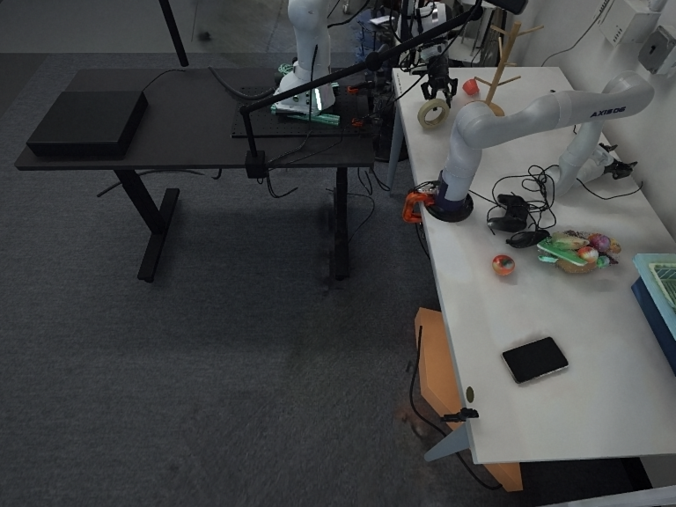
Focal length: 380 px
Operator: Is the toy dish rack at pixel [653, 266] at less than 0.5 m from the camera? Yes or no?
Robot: no
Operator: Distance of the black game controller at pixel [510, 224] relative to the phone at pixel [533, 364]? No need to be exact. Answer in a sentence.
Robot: As the crow flies, the phone at pixel [533, 364] to the black game controller at pixel [510, 224] is 0.4 m.
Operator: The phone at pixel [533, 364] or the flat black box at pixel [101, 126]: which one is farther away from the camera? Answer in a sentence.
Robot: When the phone at pixel [533, 364] and the flat black box at pixel [101, 126] are compared by camera distance, the farther is the flat black box.
